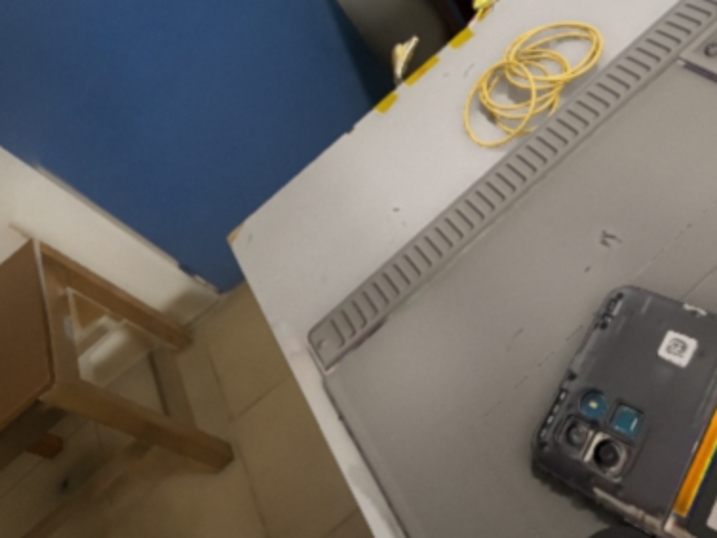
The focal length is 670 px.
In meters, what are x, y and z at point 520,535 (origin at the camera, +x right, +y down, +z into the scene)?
(0.055, 0.089, 0.230)

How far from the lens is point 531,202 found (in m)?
0.29

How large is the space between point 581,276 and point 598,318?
25 millimetres

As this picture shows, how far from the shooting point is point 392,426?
27.7 centimetres

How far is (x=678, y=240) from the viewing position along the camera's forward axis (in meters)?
0.25

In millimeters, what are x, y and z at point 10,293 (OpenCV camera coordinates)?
(-645, 39, 1342)

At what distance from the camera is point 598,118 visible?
0.29 m

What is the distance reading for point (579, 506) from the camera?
224 mm

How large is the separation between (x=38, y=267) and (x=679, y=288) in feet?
4.36

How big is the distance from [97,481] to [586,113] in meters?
1.28

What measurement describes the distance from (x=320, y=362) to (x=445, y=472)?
0.270 ft

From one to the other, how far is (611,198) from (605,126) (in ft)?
0.13

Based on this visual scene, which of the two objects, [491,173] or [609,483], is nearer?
[609,483]

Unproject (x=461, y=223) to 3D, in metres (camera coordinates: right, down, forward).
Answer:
(0.049, -0.022, 0.306)

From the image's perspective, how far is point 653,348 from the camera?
8.88 inches

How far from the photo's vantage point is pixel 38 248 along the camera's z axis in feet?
4.61

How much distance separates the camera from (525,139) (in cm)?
31.0

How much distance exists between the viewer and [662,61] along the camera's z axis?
0.944 feet

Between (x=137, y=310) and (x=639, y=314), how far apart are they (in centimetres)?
148.2
